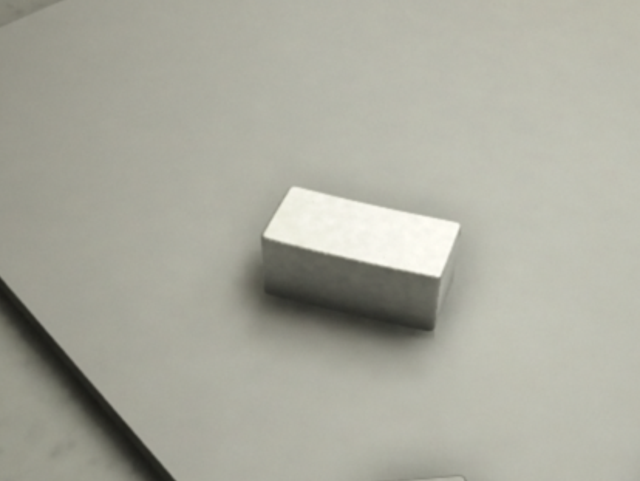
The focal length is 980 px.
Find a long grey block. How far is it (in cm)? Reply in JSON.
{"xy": [379, 283], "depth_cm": 23.2}
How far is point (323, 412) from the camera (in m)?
0.223
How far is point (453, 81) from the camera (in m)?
0.312
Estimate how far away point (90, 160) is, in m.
0.273
